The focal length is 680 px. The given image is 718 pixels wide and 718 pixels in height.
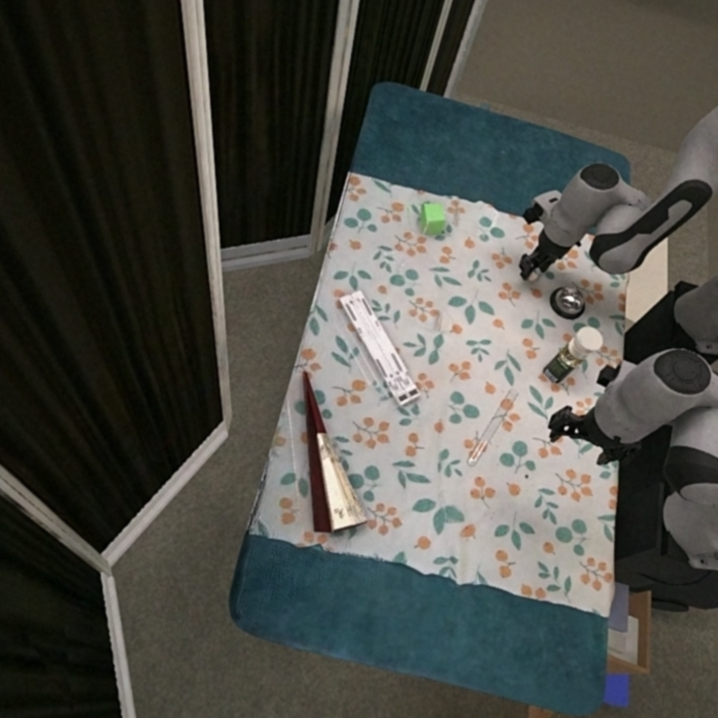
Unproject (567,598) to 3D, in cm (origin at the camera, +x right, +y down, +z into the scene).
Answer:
(40.0, 45.8, 129.6)

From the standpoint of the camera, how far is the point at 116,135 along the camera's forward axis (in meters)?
0.81

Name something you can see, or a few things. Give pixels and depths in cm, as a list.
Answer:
- glass tube (495, 420): 141.4 cm
- green cube (434, 222): 157.8 cm
- meat can (566, 366): 141.9 cm
- long white bar (364, 326): 146.9 cm

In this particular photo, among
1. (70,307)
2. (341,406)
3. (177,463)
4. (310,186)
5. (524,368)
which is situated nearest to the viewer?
(70,307)

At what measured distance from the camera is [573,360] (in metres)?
1.42

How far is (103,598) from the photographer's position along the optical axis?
5.579 ft

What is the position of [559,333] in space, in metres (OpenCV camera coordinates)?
(0.458, -0.058, 1.552)

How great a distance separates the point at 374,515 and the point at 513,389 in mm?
419

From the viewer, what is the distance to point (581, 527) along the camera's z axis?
136.1 centimetres

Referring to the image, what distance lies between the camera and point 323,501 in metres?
1.30

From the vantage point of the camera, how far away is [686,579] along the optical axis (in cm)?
191.7

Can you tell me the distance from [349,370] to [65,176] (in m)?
0.76

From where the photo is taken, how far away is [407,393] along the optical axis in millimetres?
1421

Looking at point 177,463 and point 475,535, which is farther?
point 177,463

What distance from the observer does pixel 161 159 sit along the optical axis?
35.95 inches

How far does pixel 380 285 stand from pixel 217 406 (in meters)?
0.59

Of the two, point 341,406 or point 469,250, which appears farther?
point 469,250

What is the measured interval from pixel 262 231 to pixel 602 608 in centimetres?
147.2
